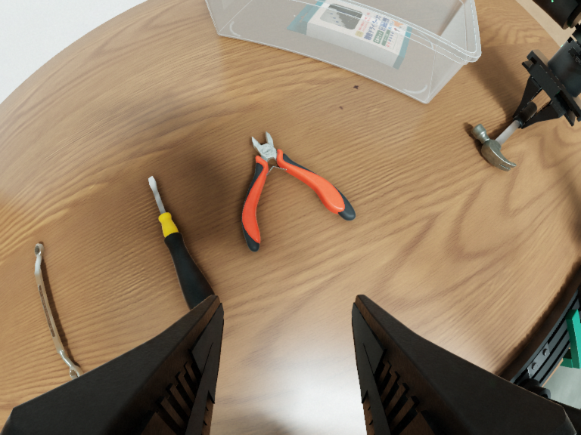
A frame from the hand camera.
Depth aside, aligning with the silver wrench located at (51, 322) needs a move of 252 millimeters left and 111 millimeters down.
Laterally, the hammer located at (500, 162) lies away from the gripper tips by 245 millimeters right.
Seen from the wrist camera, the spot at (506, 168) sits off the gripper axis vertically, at 19 millimeters up.
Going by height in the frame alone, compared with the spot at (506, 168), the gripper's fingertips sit lower.
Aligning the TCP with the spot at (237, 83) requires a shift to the left.
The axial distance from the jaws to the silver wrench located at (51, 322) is 57 millimeters.
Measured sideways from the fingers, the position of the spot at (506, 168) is 259 millimeters right.
